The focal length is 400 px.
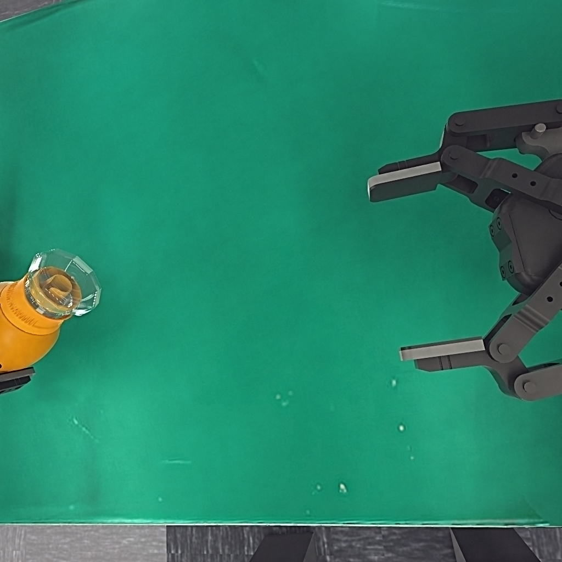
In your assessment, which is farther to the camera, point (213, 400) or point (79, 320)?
point (79, 320)

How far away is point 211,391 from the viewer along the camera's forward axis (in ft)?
1.57

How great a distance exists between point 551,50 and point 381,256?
31.1cm

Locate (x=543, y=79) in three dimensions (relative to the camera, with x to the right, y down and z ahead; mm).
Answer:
(303, -232, 460)

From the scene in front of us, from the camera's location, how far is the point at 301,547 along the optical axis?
102.5cm

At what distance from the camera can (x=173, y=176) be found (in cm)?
54.9

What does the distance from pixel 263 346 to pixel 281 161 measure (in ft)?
0.78

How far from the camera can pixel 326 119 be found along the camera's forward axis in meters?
0.51

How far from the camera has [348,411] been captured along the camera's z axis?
44.1 centimetres

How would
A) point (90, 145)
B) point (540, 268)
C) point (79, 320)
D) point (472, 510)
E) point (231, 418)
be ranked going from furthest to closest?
point (90, 145) > point (79, 320) > point (231, 418) > point (472, 510) > point (540, 268)

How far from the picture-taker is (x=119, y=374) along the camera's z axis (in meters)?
0.51

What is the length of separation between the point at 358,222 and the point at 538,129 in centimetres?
28.0

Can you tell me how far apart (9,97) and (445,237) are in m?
0.70

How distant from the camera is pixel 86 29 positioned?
637mm

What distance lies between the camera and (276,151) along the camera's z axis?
1.707ft

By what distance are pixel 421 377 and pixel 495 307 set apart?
109mm

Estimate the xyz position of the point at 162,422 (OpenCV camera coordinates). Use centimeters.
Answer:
(-14.5, 17.3, 48.7)

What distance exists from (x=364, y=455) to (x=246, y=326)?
19.5 cm

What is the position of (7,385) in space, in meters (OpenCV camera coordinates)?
(-0.244, 0.093, 0.355)

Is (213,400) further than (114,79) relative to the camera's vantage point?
No

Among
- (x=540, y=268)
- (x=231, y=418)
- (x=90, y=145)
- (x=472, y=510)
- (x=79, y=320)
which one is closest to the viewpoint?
(x=540, y=268)

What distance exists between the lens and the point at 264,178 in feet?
1.70

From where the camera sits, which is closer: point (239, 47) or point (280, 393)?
point (280, 393)
